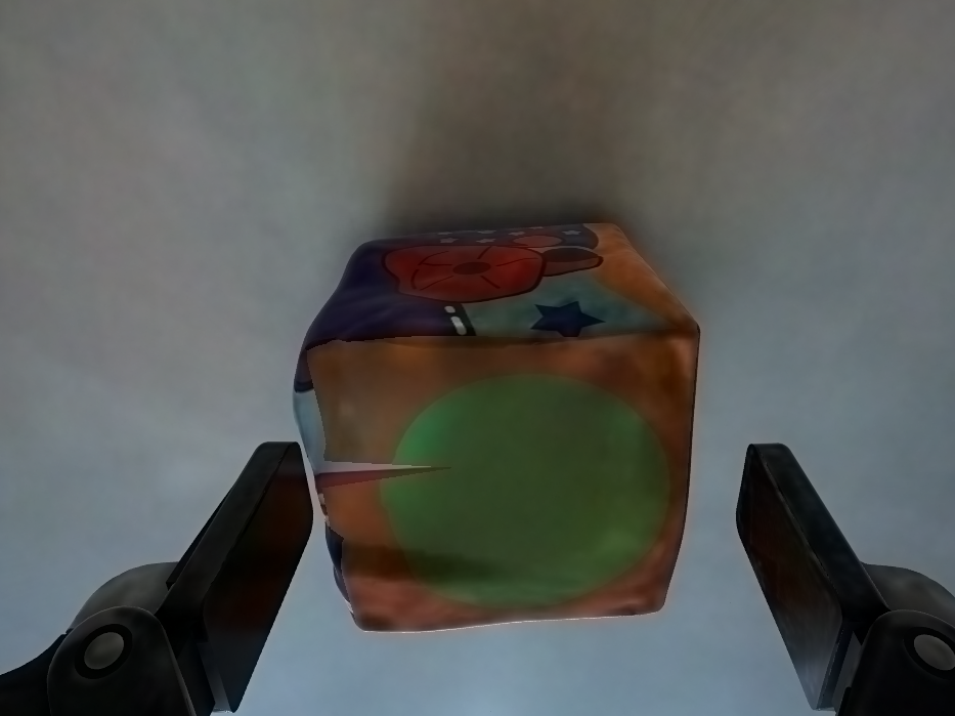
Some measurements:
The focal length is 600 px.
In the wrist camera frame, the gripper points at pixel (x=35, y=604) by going down.
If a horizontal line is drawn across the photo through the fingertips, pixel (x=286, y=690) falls below it.
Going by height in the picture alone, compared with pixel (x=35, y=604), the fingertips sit higher.
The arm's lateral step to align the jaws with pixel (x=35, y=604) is 7.9 inches left.
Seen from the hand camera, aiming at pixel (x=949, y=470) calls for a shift down.
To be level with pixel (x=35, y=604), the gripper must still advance 2.7 inches.
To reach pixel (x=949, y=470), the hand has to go right.
